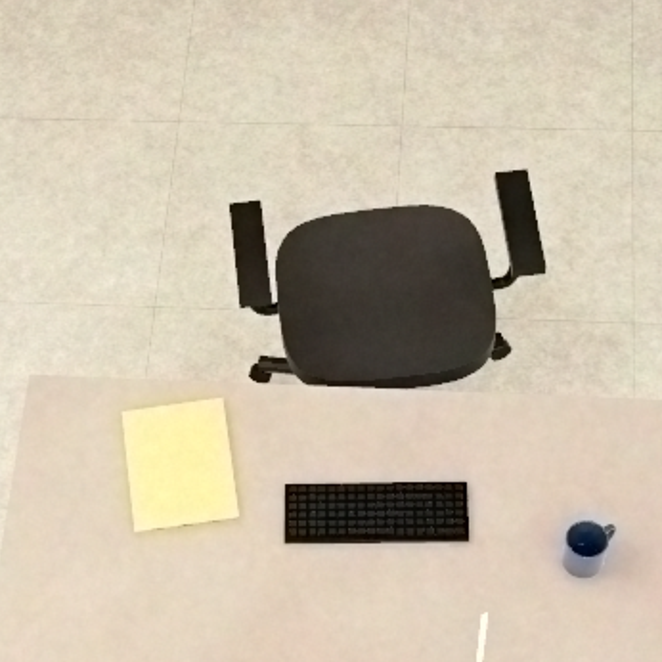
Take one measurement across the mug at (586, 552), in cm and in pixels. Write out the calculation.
Physical size ≈ 11.1 cm
Endpoints: (582, 577), (592, 520)
Apparent size = √((592 − 582)² + (577 − 520)²) = 58 px
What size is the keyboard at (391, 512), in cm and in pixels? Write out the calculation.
Physical size ≈ 35.8 cm
Endpoints: (285, 512), (468, 512)
Apparent size = 468 − 285 = 183 px
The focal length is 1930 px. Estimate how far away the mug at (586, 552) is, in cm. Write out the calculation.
Depth = focal length × physical size ÷ apparent size = 1930 × 11.1 ÷ 58 = 369.4 cm
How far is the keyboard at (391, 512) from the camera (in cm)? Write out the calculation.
Depth = focal length × physical size ÷ apparent size = 1930 × 35.8 ÷ 183 = 377.6 cm
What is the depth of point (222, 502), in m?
3.85
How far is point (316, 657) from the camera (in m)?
3.68
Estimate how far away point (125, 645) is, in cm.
373.5
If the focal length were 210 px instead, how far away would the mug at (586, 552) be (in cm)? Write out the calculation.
Depth = focal length × physical size ÷ apparent size = 210 × 11.1 ÷ 58 = 40.2 cm
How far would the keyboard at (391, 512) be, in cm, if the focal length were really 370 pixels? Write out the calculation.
Depth = focal length × physical size ÷ apparent size = 370 × 35.8 ÷ 183 = 72.4 cm
